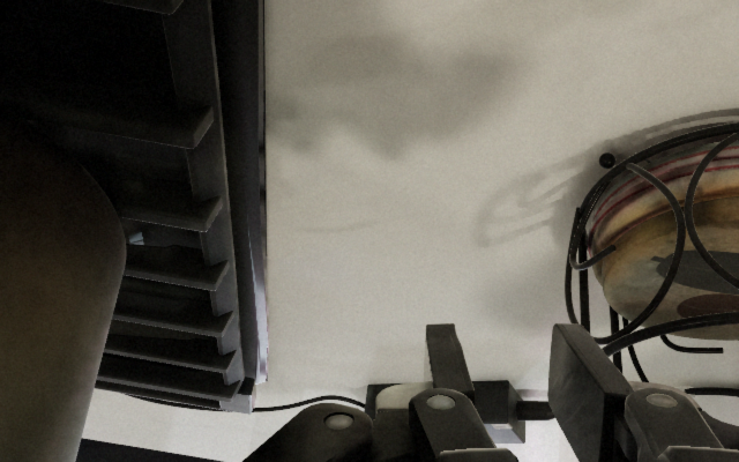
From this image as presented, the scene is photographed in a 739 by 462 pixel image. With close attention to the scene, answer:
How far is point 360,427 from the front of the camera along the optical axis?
0.12m

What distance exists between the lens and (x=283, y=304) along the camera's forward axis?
42.3 cm

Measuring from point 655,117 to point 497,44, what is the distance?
6.5cm

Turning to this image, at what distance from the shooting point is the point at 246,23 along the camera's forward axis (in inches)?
8.86

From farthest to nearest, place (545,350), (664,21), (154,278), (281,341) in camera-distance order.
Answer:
(281,341)
(545,350)
(154,278)
(664,21)

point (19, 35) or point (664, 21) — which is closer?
point (664, 21)

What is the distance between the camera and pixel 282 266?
1.248ft

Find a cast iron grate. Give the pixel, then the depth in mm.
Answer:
(210, 266), 336 mm

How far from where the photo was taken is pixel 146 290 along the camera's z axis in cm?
47.9

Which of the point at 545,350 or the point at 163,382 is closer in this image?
the point at 545,350

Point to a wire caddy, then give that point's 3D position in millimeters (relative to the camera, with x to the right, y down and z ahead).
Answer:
[621, 337], at (78, 33, 217)

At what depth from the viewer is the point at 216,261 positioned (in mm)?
335

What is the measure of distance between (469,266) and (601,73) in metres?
0.14

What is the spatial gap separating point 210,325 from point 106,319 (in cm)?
12.0

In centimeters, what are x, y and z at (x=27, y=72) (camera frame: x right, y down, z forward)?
(-14.7, -6.8, 30.2)

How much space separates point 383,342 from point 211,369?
0.361 ft

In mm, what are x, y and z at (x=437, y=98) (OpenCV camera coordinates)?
(24, -48, 252)

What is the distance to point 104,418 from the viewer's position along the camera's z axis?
732mm

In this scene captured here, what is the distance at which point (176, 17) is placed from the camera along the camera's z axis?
8.01 inches
